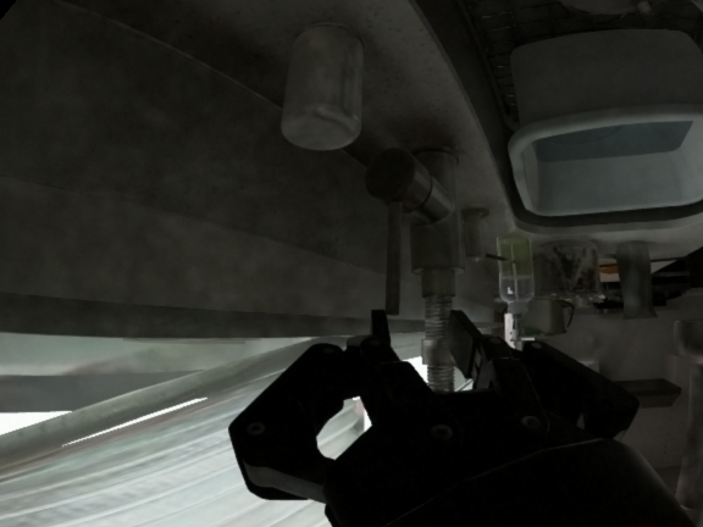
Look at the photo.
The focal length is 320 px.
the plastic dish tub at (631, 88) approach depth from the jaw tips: 4.1 inches
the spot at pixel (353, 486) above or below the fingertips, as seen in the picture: below
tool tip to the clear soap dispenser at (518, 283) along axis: 12.4 inches
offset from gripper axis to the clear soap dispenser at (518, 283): right 9.8 inches / down 2.8 inches
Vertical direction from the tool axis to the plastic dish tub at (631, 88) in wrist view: up
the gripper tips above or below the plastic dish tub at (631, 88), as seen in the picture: below
